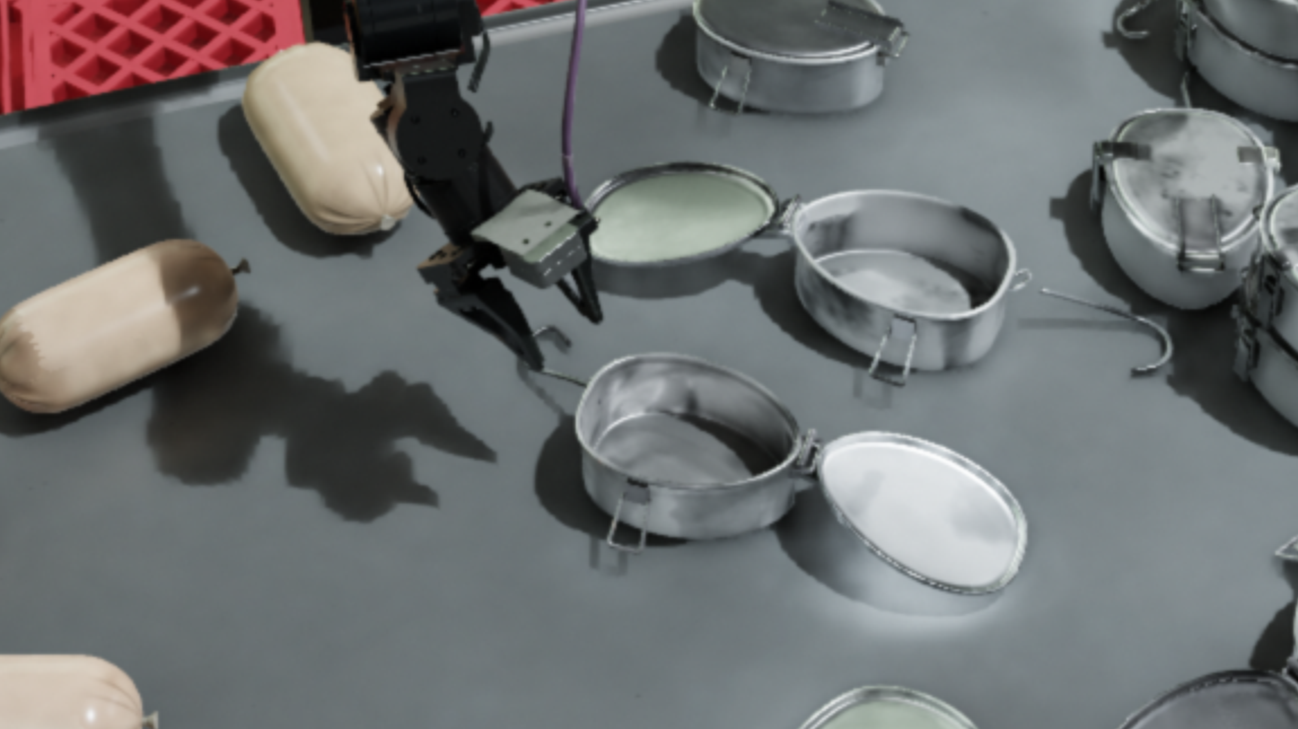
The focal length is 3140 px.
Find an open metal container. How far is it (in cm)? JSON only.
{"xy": [680, 452], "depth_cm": 224.1}
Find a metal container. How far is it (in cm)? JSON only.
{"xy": [1290, 100], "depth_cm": 247.4}
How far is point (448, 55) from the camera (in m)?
2.106
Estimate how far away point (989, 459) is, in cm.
223.3
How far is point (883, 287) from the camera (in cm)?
235.6
